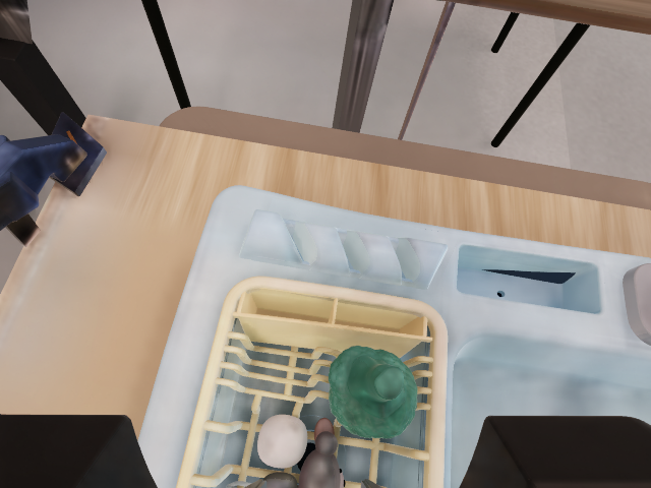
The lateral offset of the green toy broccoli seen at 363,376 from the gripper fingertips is 24 mm to the right.
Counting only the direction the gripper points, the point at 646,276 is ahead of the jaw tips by 128 mm.
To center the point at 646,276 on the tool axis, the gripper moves 209 mm to the right and 25 mm up.
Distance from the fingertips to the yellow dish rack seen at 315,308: 126 mm.
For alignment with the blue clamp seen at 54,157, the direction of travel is left.
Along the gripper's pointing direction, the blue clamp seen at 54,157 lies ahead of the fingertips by 212 mm.
